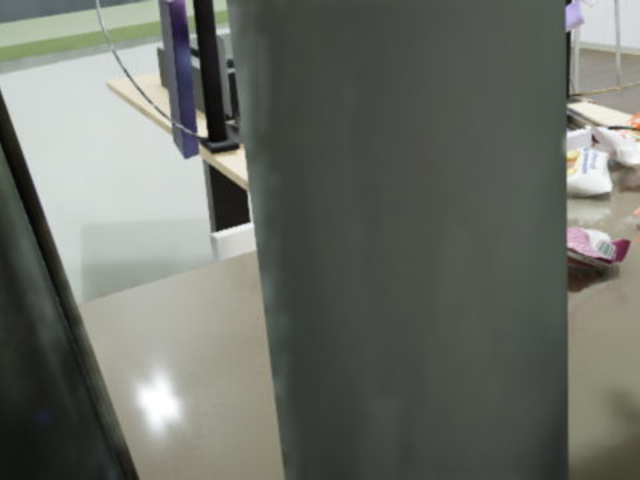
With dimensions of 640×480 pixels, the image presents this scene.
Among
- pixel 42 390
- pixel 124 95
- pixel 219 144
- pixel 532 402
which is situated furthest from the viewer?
pixel 124 95

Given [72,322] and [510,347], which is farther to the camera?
[72,322]

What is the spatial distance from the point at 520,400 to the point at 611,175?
777mm

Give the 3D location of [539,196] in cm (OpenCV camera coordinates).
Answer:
(8.1, -1.6, 36.8)

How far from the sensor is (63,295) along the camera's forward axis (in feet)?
1.578

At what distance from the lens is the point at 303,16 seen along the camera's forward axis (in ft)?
1.105

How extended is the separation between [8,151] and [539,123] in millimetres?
234

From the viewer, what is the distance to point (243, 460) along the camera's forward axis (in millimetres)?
634

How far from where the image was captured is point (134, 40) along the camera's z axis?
9.430 ft

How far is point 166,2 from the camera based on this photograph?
159.6 centimetres

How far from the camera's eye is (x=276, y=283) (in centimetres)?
39.4

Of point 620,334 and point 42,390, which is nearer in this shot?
point 42,390

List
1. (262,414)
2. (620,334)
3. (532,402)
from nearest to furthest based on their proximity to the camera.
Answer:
(532,402) < (262,414) < (620,334)

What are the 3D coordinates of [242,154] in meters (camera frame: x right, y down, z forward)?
(-0.130, -0.144, 1.662)

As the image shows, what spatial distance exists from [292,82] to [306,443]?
0.502ft

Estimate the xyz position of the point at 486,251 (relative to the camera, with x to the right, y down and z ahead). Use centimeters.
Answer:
(6.0, 0.4, 36.0)

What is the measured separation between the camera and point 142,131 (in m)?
2.959

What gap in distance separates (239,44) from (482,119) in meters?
0.095

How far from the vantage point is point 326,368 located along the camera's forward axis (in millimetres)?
387

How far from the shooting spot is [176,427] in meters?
0.680

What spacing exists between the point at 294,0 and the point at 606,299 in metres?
0.549

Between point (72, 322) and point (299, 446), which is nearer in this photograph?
point (299, 446)

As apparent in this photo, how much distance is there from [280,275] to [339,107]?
79 mm
